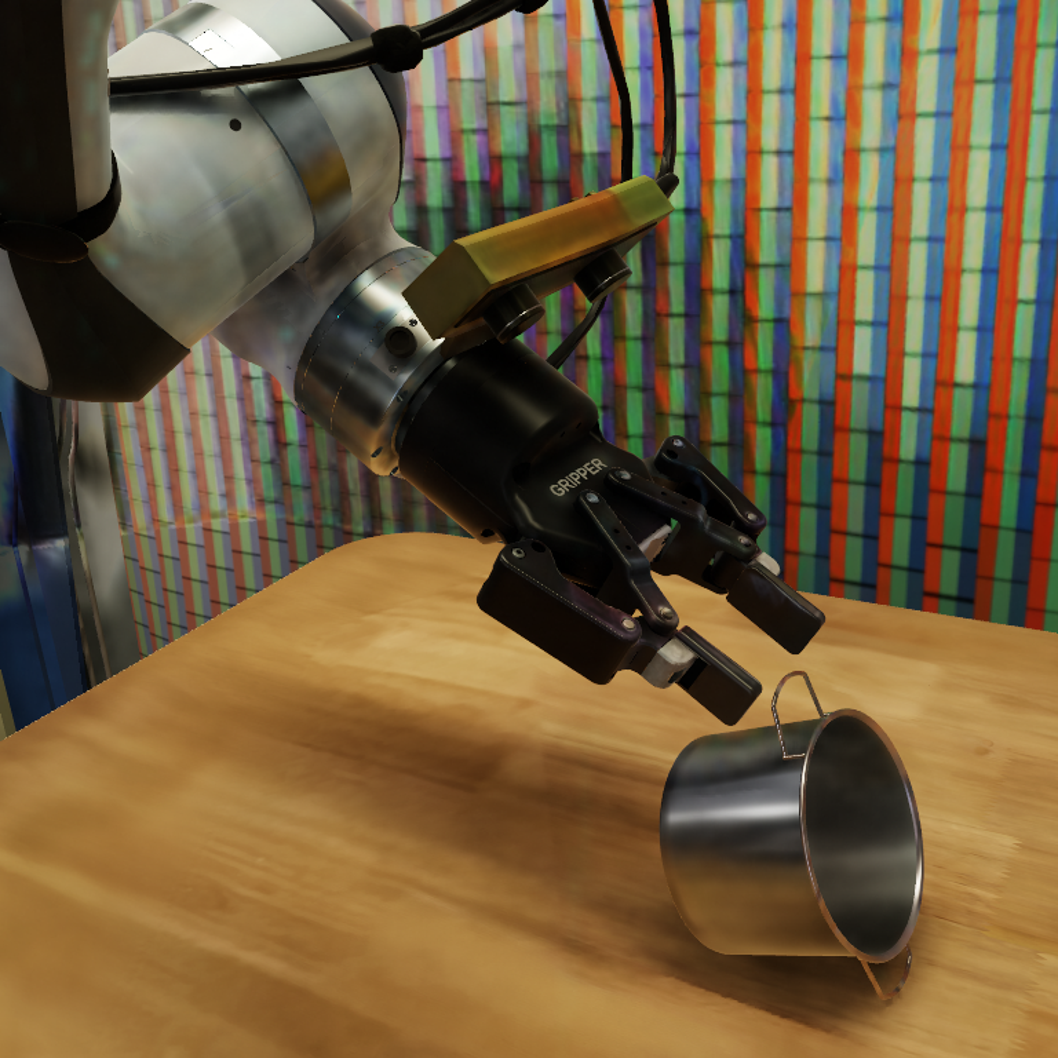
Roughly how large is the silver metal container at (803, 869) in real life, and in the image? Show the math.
Actual size: about 11.4 cm
Edge pixels: (665, 784), (924, 858)
Size in pixels = sqrt((924 - 665)^2 + (858 - 784)^2) = 269 px
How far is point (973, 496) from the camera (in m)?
1.00
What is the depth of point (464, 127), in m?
1.12
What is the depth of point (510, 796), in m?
0.65
